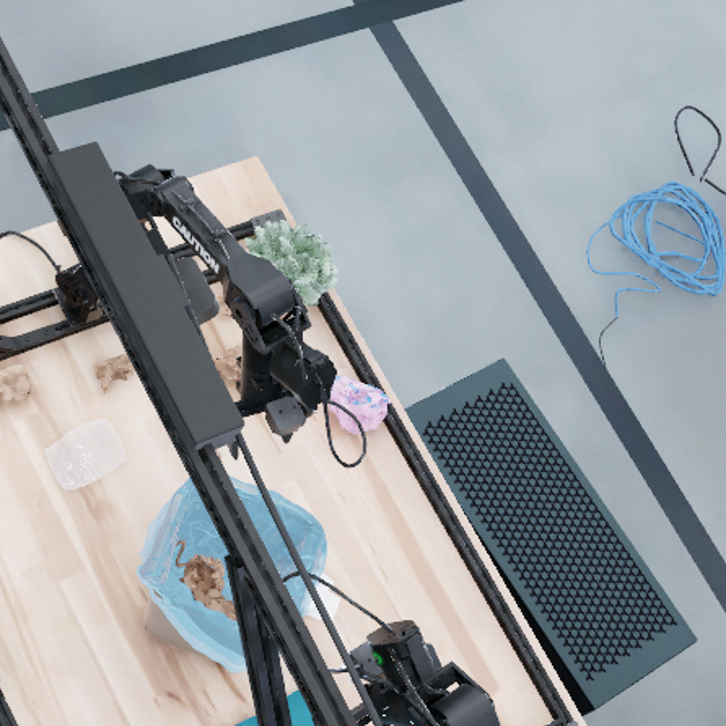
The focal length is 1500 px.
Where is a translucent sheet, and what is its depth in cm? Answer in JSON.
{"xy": [83, 456], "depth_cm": 220.3}
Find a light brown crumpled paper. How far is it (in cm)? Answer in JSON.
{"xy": [8, 384], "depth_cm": 219.8}
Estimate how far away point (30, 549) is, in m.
2.14
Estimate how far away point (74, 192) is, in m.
1.11
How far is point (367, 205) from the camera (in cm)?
345.5
